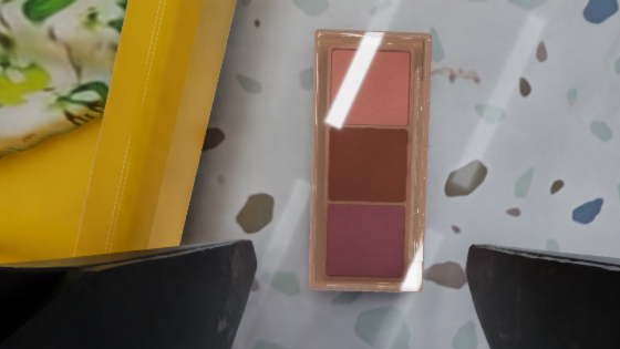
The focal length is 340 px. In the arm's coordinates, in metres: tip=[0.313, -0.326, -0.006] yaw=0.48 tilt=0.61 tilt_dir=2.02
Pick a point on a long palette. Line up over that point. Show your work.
Long palette: at (379, 143)
Where the gripper would land: (355, 225)
Error right in the picture ≈ 0.009 m
Error up in the picture ≈ 0.033 m
Picture right, in the arm's axes = (cos(yaw), sin(yaw)) = (cos(0.48), sin(0.48)) = (0.887, 0.462)
Picture up, in the arm's axes = (-sin(yaw), cos(yaw)) = (-0.462, 0.887)
Move = error right × picture right + error up × picture up = 0.009 × (0.887, 0.462) + 0.033 × (-0.462, 0.887) = (-0.007, 0.033) m
Target = tip + move = (0.313, -0.326) + (-0.007, 0.033) = (0.306, -0.293) m
Length of the move = √((-0.007)² + 0.033²) = 0.034 m
Lined up to begin with (within 0.02 m)? 0.034 ≥ 0.02, so no
